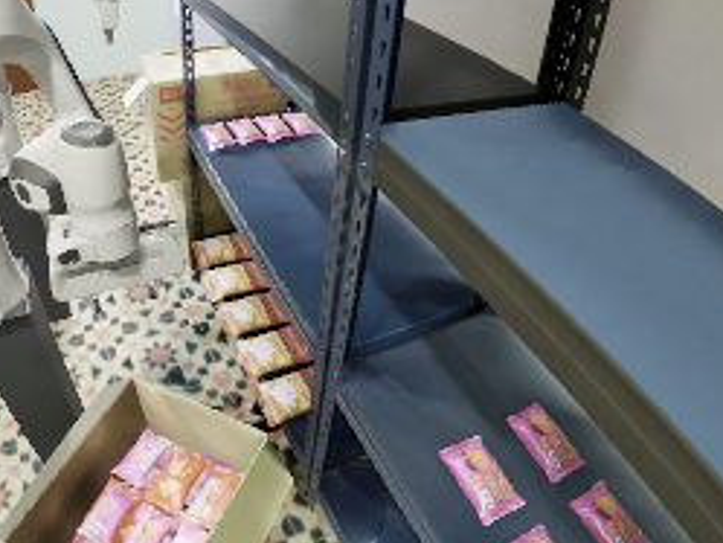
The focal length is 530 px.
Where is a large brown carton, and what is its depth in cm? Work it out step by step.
Location: (166, 140)
Endpoints: (152, 55), (159, 182)
Span in pixels = √((159 − 152)² + (182 − 55)²) = 127 px
True span ≈ 38.2 cm
Depth = focal length × true span / span in pixels = 530 × 38.2 / 127 = 159.4 cm
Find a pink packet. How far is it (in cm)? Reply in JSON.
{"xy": [143, 529], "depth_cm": 89.2}
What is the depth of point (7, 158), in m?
1.228
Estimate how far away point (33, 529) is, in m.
0.773
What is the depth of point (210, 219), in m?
1.738
